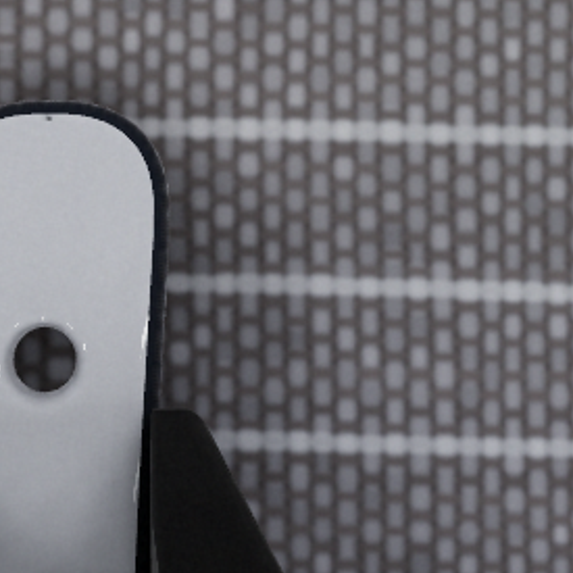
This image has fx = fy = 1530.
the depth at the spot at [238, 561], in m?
about 0.082 meters

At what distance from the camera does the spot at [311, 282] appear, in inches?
about 5.0 inches

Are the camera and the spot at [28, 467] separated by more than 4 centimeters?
yes

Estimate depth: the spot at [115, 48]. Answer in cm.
about 12.4 centimeters

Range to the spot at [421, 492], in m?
about 0.127 meters

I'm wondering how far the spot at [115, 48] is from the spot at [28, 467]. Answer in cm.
about 3.9 centimeters

